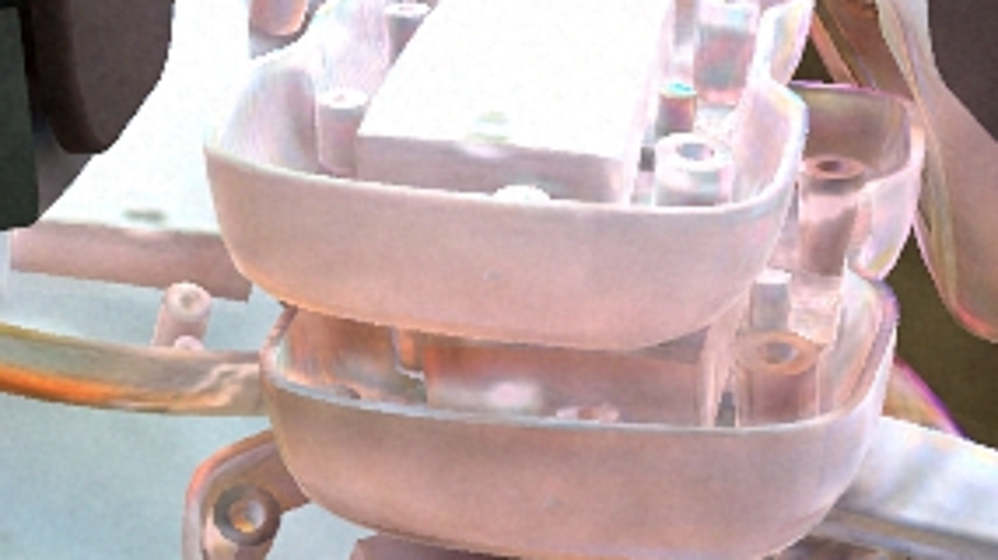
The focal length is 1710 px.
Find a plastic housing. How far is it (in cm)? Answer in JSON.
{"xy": [502, 190], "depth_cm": 15.7}
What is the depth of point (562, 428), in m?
0.14
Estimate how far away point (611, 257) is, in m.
0.14
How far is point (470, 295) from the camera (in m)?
0.15
